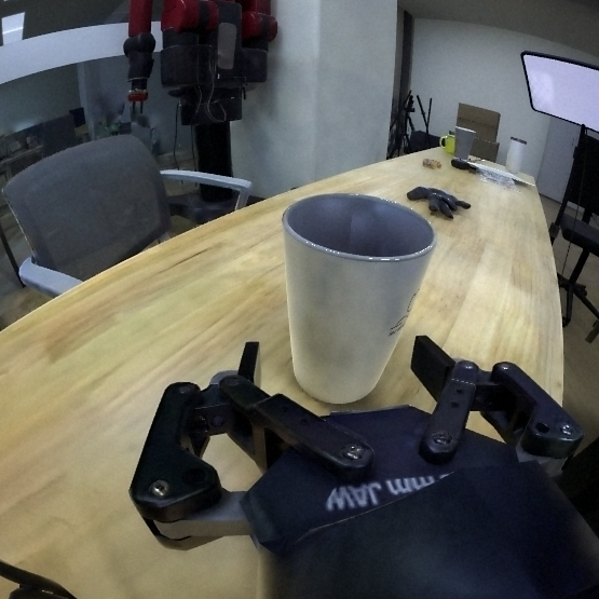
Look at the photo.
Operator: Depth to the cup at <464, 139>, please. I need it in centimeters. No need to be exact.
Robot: 94 cm.
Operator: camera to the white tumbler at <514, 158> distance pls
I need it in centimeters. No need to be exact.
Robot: 98 cm.
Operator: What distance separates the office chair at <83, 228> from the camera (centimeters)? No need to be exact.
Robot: 53 cm.
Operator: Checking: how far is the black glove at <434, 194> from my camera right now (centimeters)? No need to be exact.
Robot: 53 cm.
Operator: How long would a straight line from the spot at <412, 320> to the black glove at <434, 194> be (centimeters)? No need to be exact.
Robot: 38 cm.
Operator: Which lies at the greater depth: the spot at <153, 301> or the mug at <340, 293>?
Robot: The spot at <153, 301>.
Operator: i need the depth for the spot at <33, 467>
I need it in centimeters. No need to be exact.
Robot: 14 cm.
